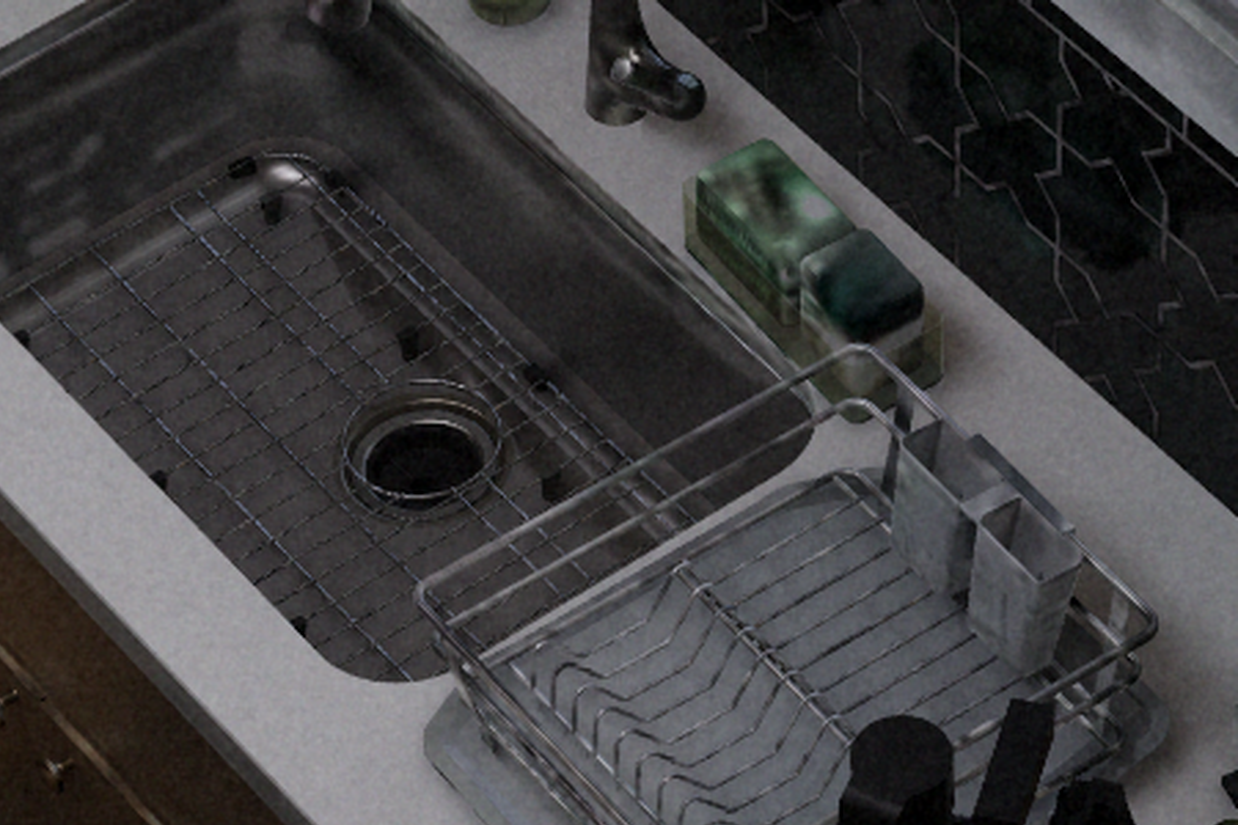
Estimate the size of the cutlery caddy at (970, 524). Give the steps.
Actual size ≈ 15.7 cm
Opposite edges: (899, 452), (1064, 620)
Size in pixels = √((1064 − 899)² + (620 − 452)²) = 235 px
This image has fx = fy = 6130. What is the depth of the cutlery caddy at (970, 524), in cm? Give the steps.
Depth = focal length × actual size ÷ size in pixels = 6130 × 15.7 ÷ 235 = 409.5 cm
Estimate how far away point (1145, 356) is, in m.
4.145
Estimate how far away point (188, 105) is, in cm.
468.6
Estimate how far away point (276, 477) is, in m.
4.582
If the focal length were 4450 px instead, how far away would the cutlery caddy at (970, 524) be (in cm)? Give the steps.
Depth = focal length × actual size ÷ size in pixels = 4450 × 15.7 ÷ 235 = 297.3 cm
